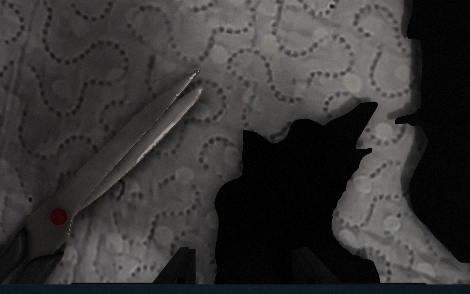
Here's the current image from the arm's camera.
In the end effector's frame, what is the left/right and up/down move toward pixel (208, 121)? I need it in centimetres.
The sideways and vertical offset from the gripper's axis to pixel (208, 121) is 1.7cm left and 6.8cm up.
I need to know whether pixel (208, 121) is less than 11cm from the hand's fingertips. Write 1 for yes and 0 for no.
1
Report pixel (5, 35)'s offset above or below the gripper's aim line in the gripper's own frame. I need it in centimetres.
The TCP, moving up or down in gripper coordinates to center on pixel (5, 35), needs to go 10.8cm up.
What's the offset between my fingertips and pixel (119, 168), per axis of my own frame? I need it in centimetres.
5.8cm left, 4.6cm up and 1.1cm forward, relative to the hand.
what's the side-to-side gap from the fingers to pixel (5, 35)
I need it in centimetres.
11.2cm left, approximately.
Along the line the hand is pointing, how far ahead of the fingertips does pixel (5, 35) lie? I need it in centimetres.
1.4cm more.
